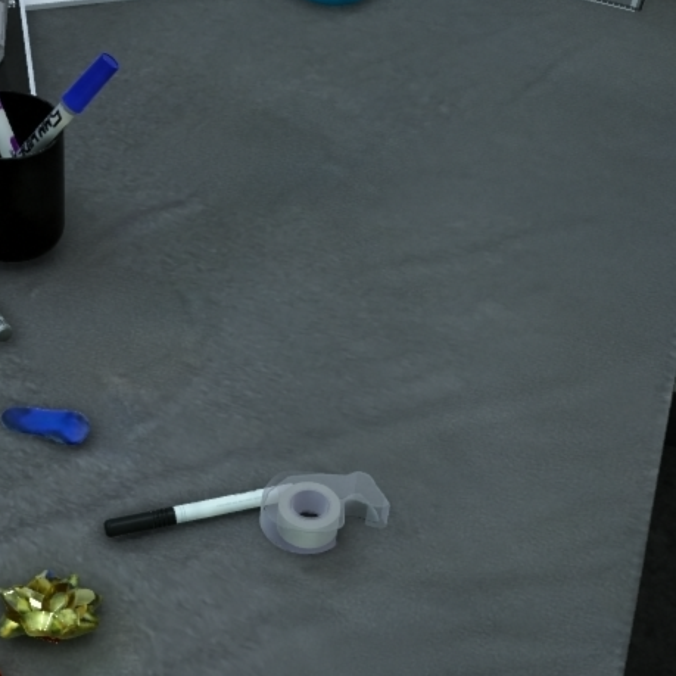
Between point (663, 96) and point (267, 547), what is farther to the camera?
point (663, 96)

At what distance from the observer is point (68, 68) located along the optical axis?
4.568 feet

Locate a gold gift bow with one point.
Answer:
(39,613)

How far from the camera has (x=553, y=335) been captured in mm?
1205

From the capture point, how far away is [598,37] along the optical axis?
1.522m

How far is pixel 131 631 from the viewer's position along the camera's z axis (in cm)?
96.8

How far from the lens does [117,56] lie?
1.413 m

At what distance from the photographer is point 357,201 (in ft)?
4.255

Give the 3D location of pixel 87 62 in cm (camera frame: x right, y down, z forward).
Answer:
(-21.8, -24.0, 140.2)

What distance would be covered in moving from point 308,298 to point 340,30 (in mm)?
376

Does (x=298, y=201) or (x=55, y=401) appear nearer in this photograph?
(x=55, y=401)

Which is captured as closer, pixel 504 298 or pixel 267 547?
pixel 267 547

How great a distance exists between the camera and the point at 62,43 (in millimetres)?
1421

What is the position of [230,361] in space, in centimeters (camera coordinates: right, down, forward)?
(-7.8, 1.7, 114.8)

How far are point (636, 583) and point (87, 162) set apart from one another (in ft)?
1.880

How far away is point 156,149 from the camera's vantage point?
1325mm

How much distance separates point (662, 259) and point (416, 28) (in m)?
0.366

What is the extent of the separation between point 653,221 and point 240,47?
1.339 feet
